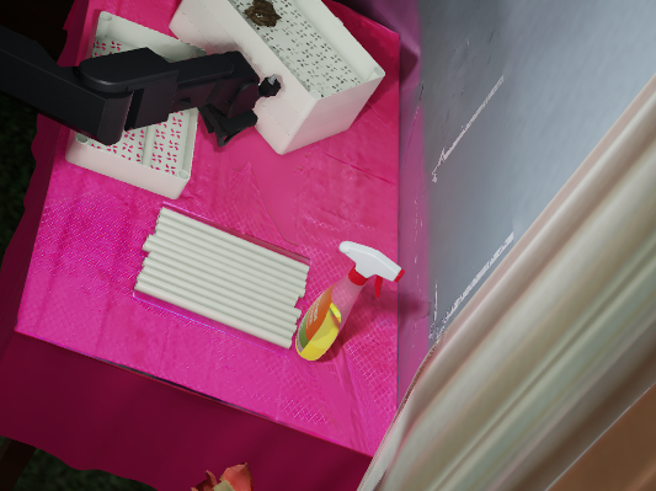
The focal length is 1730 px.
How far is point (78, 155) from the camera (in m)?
2.976
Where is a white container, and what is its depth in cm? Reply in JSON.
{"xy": [334, 36], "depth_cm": 335.1}
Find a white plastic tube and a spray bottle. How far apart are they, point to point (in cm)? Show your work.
White plastic tube: at (251, 245), depth ≈ 303.7 cm
Spray bottle: at (369, 263), depth ≈ 281.0 cm
Offset across the image ≈ 20.8 cm
Depth offset = 303.7 - 281.0 = 22.7 cm
Total distance = √(offset across the image² + depth offset²) = √(20.8² + 22.7²) = 30.8 cm
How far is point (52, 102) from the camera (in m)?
2.626
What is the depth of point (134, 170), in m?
2.998
